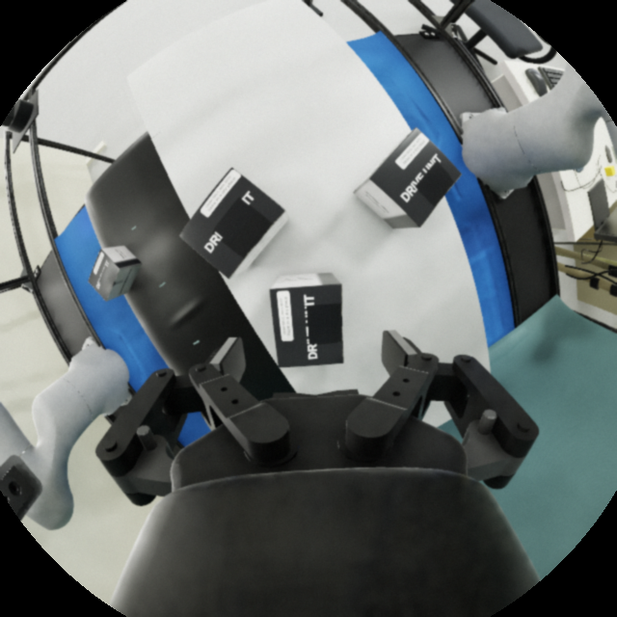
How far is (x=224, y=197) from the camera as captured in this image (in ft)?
0.45

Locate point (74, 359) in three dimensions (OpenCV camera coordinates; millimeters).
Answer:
(-483, 104, 339)

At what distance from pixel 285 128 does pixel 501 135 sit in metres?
0.33

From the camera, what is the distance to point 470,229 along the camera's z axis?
0.37m

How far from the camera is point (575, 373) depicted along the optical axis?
0.25 metres

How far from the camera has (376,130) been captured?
172 millimetres

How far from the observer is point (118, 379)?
1.306 ft

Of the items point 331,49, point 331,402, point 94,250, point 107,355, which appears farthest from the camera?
point 107,355

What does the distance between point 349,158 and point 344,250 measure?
81mm

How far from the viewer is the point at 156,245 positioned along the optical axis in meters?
0.29

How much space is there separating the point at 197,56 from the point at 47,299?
0.66m

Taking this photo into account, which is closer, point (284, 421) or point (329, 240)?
point (284, 421)

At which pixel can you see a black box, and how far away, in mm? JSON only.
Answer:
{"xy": [312, 298], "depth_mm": 158}

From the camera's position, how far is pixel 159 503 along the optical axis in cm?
2.5

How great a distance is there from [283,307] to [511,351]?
0.52 meters

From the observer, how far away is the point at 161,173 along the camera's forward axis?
0.27 meters

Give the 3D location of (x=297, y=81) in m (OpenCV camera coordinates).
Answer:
(-0.010, -0.205, 0.156)

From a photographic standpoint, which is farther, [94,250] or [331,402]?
[94,250]
